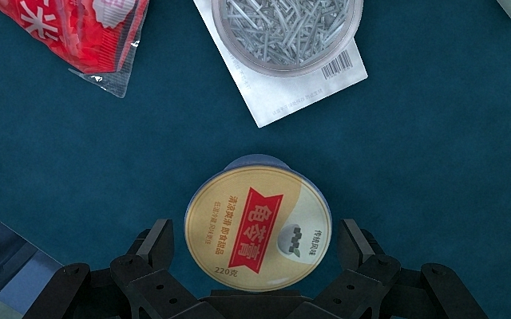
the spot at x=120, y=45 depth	18.5 cm
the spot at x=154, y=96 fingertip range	9.7 cm
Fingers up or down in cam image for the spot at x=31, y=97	up
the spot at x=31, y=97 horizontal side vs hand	left
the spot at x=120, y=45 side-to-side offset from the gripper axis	7.1 cm to the left
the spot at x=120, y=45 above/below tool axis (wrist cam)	9.6 cm up
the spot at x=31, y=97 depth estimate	20.7 cm
